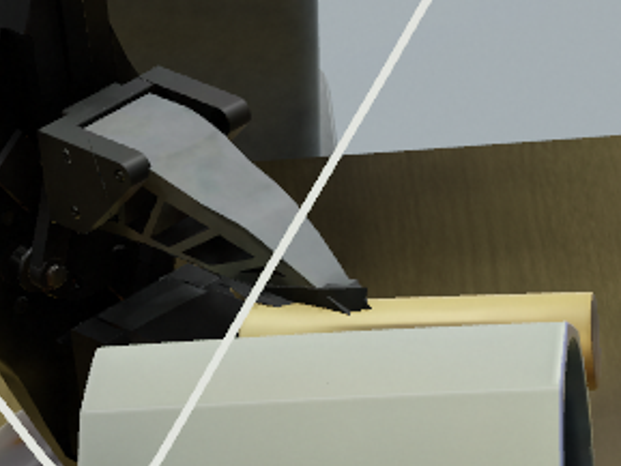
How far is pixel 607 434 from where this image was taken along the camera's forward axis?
1.508 meters

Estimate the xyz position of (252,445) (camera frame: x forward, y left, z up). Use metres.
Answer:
(1.057, 0.012, -0.045)

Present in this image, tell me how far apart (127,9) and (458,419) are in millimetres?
587

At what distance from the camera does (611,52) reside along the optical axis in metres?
2.732

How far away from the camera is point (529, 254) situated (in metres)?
1.564

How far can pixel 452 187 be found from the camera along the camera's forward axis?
62.44 inches

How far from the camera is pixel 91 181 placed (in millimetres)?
1172

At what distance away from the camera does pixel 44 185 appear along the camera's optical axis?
47.06 inches

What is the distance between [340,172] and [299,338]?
512mm

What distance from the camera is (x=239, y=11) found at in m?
1.627

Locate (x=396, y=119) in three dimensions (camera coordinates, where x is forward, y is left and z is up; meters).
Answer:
(2.696, -0.046, 0.061)

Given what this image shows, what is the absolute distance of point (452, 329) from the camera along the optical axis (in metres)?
1.077

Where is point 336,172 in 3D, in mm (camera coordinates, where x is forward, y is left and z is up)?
(1592, -8, 19)

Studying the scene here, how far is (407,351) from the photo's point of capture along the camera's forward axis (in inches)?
42.17

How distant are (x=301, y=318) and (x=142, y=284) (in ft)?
0.292
